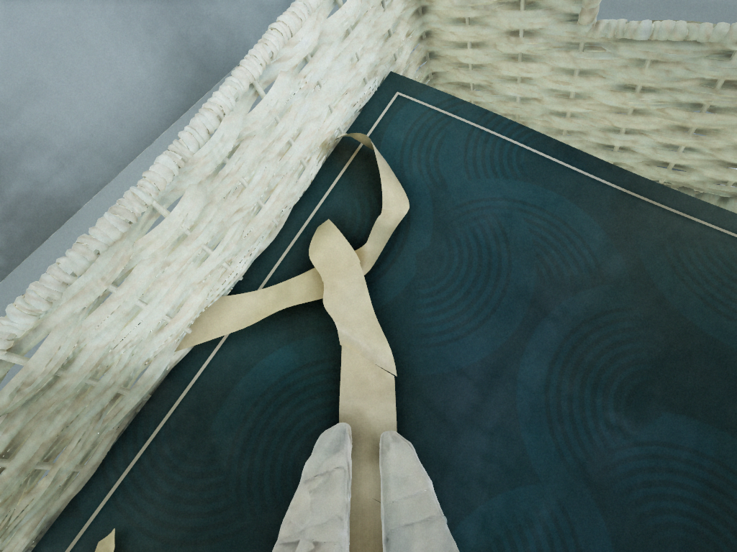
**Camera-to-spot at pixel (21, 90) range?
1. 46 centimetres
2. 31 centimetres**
2

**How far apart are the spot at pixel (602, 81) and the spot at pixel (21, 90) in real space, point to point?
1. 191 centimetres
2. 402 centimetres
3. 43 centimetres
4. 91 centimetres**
3

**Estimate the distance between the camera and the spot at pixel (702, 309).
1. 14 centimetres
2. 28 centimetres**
1

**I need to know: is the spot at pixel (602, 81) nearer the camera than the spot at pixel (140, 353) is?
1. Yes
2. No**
2

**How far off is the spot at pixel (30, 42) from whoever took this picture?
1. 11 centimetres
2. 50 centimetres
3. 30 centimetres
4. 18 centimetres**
3

